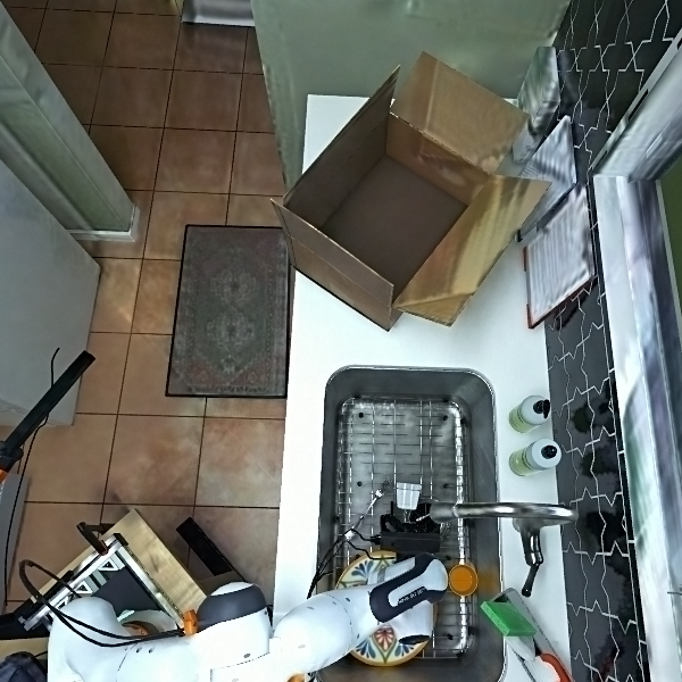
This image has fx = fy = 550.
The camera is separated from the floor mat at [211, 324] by 2.35 m.
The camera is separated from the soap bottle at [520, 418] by 1.21 m.
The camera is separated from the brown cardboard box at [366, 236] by 1.46 m.
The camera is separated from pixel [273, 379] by 2.27 m.
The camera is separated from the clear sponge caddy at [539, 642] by 1.11 m.
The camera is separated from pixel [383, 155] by 1.54 m.
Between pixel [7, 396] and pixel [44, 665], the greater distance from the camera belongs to pixel [7, 396].
